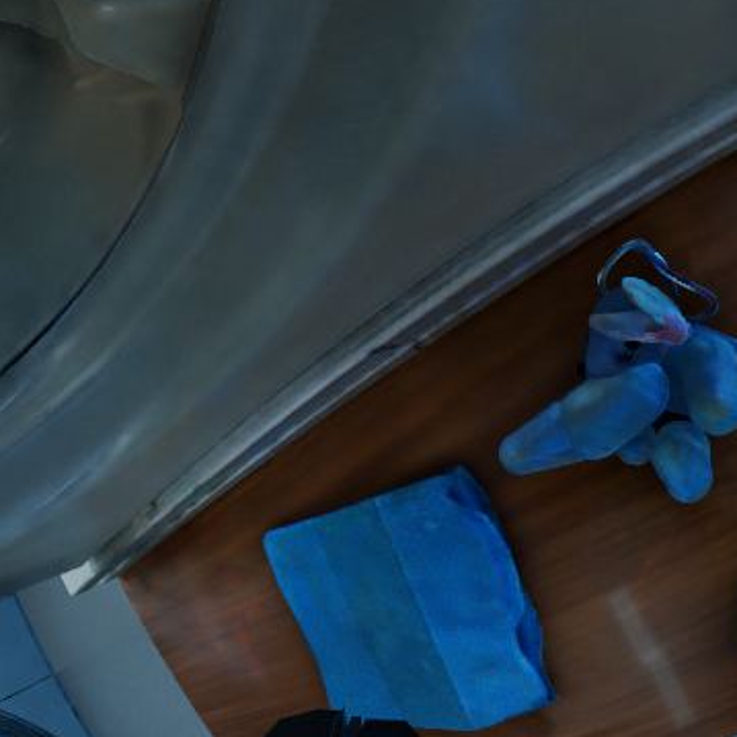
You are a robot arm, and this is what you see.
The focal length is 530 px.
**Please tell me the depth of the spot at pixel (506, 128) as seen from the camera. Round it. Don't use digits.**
Nine centimetres.

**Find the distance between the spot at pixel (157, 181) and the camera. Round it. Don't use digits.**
Eleven centimetres.

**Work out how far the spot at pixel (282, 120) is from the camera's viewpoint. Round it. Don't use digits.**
Ten centimetres.

